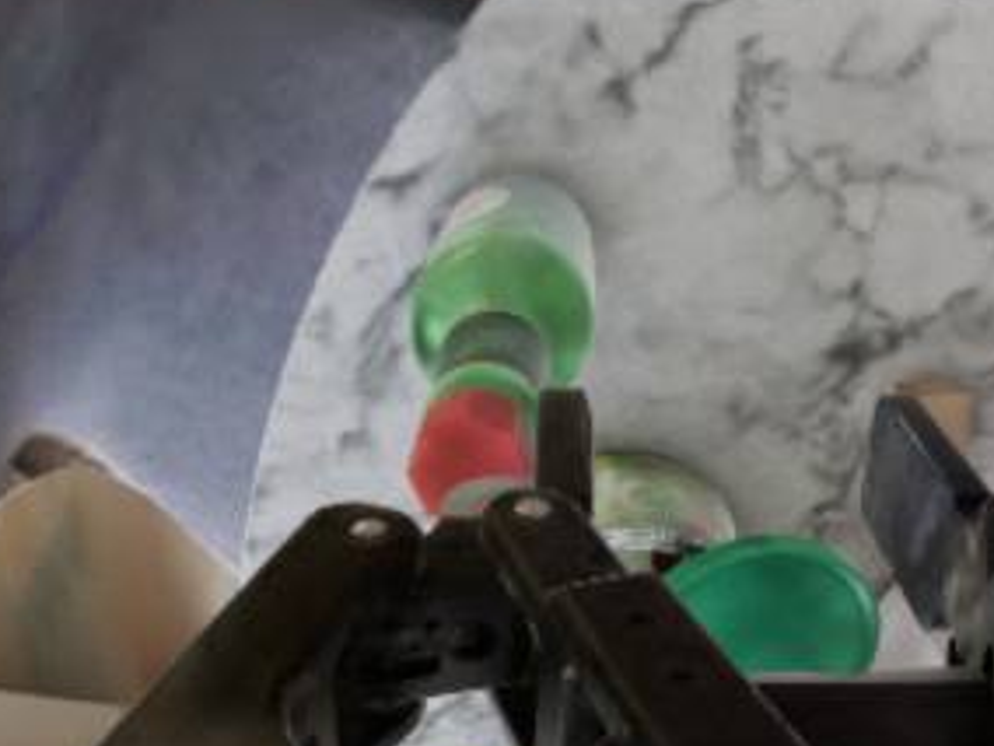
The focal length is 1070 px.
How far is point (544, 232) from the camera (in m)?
0.282
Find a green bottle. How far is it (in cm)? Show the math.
Pixel: (526, 320)
Opposite edges: (410, 309), (594, 309)
Apparent size = 594 - 410 = 184 px
Physical size ≈ 4.6 cm
Distance from the camera = focal length × physical size / apparent size = 1070 × 4.6 / 184 = 26.8 cm
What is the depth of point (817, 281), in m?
0.366
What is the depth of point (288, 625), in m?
0.099
